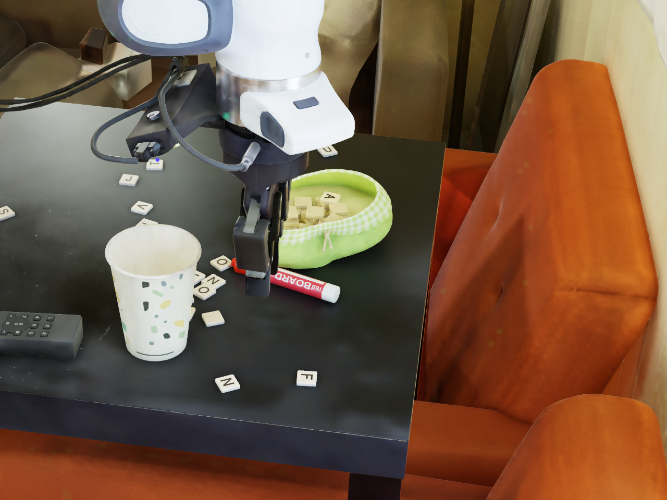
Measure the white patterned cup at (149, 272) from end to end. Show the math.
Actual size ≈ 12.9 cm
Opposite edges: (136, 356), (157, 223)
Size in the image = √((157 − 136)² + (356 − 223)²) = 135 px
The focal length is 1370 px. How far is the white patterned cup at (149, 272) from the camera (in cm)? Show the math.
Depth = focal length × actual size ÷ size in the image = 1370 × 12.9 ÷ 135 = 130.9 cm
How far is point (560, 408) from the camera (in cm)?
137.6
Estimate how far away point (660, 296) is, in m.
1.546
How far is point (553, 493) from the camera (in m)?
1.274
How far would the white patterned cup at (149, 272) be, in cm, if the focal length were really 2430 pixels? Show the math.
Depth = focal length × actual size ÷ size in the image = 2430 × 12.9 ÷ 135 = 232.2 cm
